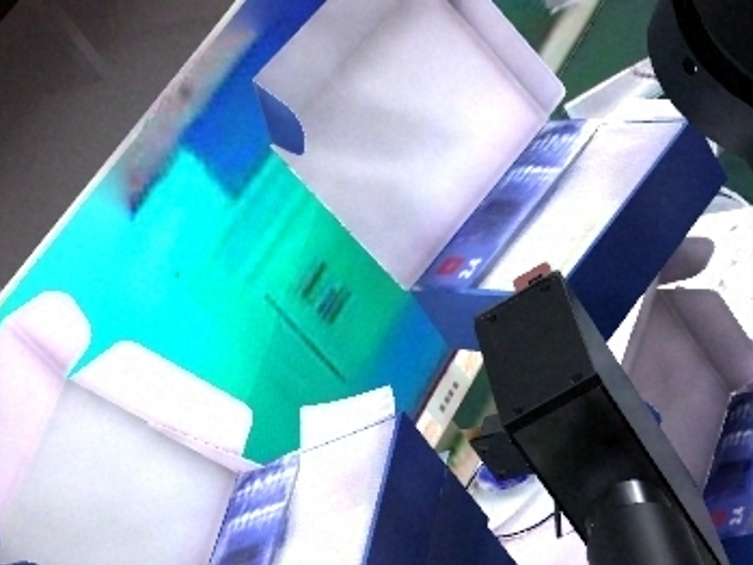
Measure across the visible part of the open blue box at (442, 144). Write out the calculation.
Physical size ≈ 14.8 cm
Opposite edges: (317, 9), (521, 229)
Apparent size = √((521 − 317)² + (229 − 9)²) = 300 px
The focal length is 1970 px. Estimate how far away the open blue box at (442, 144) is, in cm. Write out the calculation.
Distance = focal length × physical size ÷ apparent size = 1970 × 14.8 ÷ 300 = 97.2 cm
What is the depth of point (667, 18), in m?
0.561
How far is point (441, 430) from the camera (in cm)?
138.0
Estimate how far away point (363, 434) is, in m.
1.003
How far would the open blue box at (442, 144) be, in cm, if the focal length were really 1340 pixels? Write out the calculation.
Distance = focal length × physical size ÷ apparent size = 1340 × 14.8 ÷ 300 = 66.1 cm
